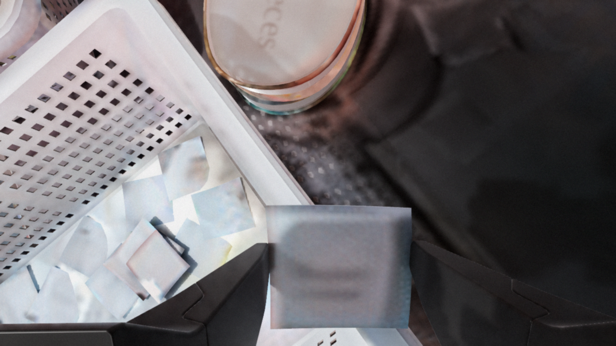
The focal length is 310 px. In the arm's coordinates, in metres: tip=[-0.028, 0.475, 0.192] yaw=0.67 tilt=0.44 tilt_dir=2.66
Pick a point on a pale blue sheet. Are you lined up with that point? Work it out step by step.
Pale blue sheet: at (224, 212)
Spot straight below the gripper: (356, 233)
Error right in the picture: about -0.119 m
Error up in the picture: about 0.020 m
Picture right, in the arm's axes = (cos(yaw), sin(yaw)) = (cos(0.67), sin(0.67)) = (0.784, 0.621)
Picture up, in the arm's axes = (-sin(yaw), cos(yaw)) = (-0.621, 0.784)
Move = error right * picture right + error up * picture up = -0.119 * (0.784, 0.621) + 0.020 * (-0.621, 0.784) = (-0.106, -0.058) m
Target = tip + move = (-0.028, 0.475) + (-0.106, -0.058) = (-0.134, 0.417) m
Distance to move = sqrt((-0.106)^2 + (-0.058)^2) = 0.121 m
Lined up (within 0.02 m)? 0.121 >= 0.02, so no
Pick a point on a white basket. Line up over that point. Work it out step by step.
White basket: at (140, 36)
Spot straight below the gripper: (356, 233)
Error right in the picture: about -0.140 m
Error up in the picture: about 0.142 m
Picture right, in the arm's axes = (cos(yaw), sin(yaw)) = (cos(0.67), sin(0.67)) = (0.784, 0.621)
Picture up, in the arm's axes = (-sin(yaw), cos(yaw)) = (-0.621, 0.784)
Move = error right * picture right + error up * picture up = -0.140 * (0.784, 0.621) + 0.142 * (-0.621, 0.784) = (-0.198, 0.024) m
Target = tip + move = (-0.028, 0.475) + (-0.198, 0.024) = (-0.226, 0.499) m
Distance to move = sqrt((-0.198)^2 + 0.024^2) = 0.199 m
Lined up before moving (within 0.02 m)? 0.199 >= 0.02, so no
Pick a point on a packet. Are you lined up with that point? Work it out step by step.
Packet: at (167, 264)
Spot straight below the gripper: (356, 233)
Error right in the picture: about -0.169 m
Error up in the picture: about -0.025 m
Picture right, in the arm's axes = (cos(yaw), sin(yaw)) = (cos(0.67), sin(0.67)) = (0.784, 0.621)
Picture up, in the arm's axes = (-sin(yaw), cos(yaw)) = (-0.621, 0.784)
Move = error right * picture right + error up * picture up = -0.169 * (0.784, 0.621) + (-0.025) * (-0.621, 0.784) = (-0.117, -0.125) m
Target = tip + move = (-0.028, 0.475) + (-0.117, -0.125) = (-0.145, 0.350) m
Distance to move = sqrt((-0.117)^2 + (-0.125)^2) = 0.171 m
Lined up (within 0.02 m)? 0.171 >= 0.02, so no
